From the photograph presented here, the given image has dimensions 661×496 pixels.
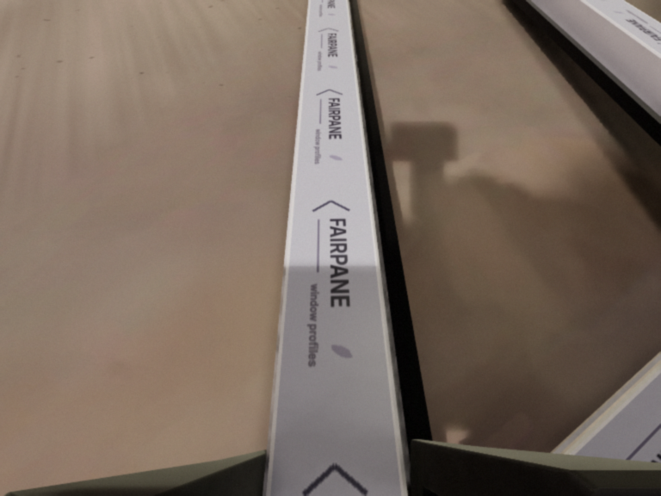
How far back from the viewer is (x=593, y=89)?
33.4 cm

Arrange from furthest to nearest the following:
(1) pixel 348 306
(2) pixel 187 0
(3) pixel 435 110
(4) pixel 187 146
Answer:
(2) pixel 187 0 → (3) pixel 435 110 → (4) pixel 187 146 → (1) pixel 348 306

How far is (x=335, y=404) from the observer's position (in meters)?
0.10

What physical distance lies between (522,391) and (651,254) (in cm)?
12.2

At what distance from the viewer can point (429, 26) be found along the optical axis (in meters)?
0.42

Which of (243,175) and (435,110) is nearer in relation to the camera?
(243,175)

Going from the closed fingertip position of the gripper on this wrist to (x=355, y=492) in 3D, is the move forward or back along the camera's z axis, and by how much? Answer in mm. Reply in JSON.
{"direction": "back", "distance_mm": 19}

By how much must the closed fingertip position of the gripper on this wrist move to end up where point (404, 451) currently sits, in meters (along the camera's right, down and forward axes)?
(0.020, 0.001, 0.011)

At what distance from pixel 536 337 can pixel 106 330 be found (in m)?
0.21

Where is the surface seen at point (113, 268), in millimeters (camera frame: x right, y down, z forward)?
(-118, 11, 215)

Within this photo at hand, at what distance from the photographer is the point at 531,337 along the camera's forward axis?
0.19 m

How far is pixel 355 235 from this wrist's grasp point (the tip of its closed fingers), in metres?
0.08

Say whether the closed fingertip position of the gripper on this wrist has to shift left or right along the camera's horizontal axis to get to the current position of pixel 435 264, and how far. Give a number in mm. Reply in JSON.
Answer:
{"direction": "right", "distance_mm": 54}

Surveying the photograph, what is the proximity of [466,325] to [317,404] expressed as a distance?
4.41 inches

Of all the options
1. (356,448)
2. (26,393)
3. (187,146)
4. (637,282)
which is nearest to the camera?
(356,448)

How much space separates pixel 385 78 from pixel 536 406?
28.2 cm

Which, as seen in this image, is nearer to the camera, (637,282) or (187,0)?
(637,282)

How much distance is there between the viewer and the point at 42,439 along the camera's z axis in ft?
0.53

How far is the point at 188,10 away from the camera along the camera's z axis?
0.45 metres

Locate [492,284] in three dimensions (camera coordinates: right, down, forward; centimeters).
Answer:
(8.5, 1.9, 20.8)

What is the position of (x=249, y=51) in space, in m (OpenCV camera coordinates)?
(-0.078, -0.189, 0.381)

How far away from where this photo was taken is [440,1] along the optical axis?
462 mm

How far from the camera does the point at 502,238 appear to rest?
22.8 centimetres

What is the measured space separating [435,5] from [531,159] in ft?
0.92

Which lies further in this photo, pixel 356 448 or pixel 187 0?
pixel 187 0

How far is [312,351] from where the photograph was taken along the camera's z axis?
0.378 ft

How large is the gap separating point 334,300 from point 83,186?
21.5 cm
